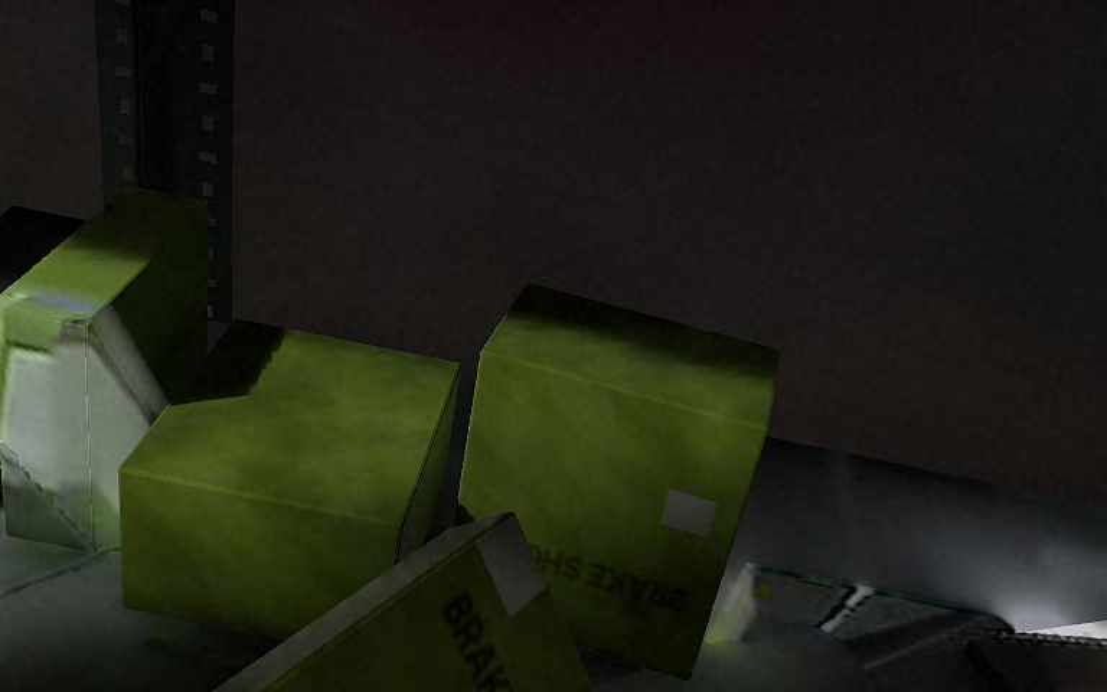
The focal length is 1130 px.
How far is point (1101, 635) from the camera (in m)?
0.579
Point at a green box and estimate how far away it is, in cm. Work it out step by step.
Pixel: (652, 436)
Endpoints: (467, 435), (740, 517)
Apparent span = sqrt((740 - 467)**2 + (517 - 435)**2) = 285 px
True span ~ 12.0 cm
Distance = focal length * true span / apparent span = 1130 * 12.0 / 285 = 47.6 cm
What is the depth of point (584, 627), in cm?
51.3
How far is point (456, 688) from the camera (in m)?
0.367
